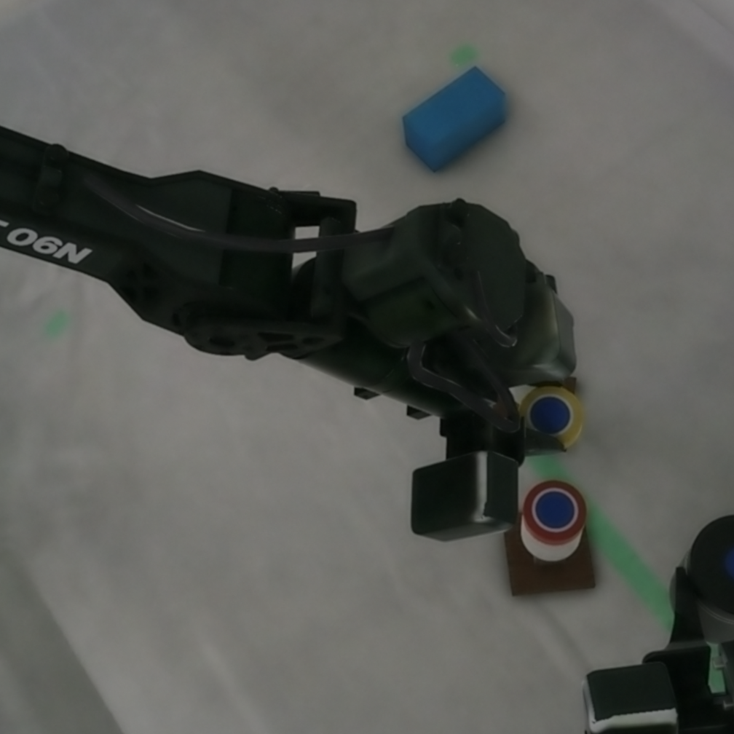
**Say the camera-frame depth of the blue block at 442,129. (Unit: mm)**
Maybe 909 mm.

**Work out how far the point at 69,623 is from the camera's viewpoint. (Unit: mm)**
Looks like 814 mm.

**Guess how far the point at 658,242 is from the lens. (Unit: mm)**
Looks like 889 mm.

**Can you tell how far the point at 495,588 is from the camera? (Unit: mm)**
The point at 495,588 sits about 791 mm away.

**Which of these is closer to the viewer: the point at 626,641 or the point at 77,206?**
It looks like the point at 77,206 is nearer.

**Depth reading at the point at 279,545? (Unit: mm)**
821 mm.

